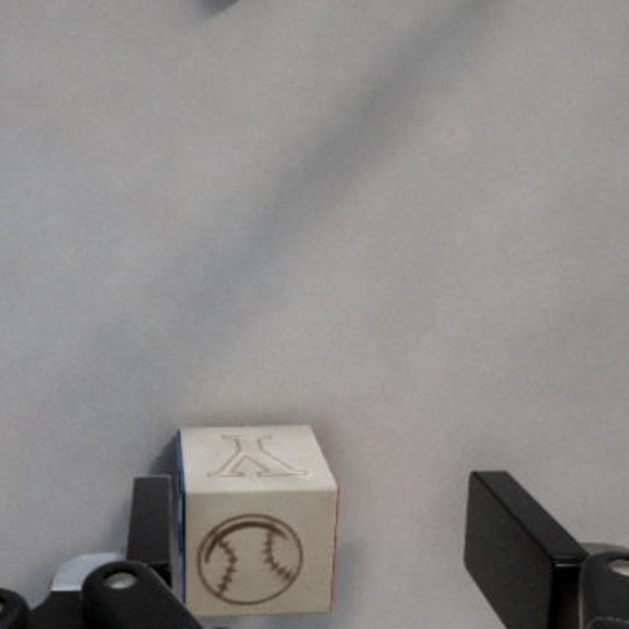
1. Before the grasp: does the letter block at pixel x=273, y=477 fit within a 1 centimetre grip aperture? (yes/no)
no
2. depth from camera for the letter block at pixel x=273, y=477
0.165 metres
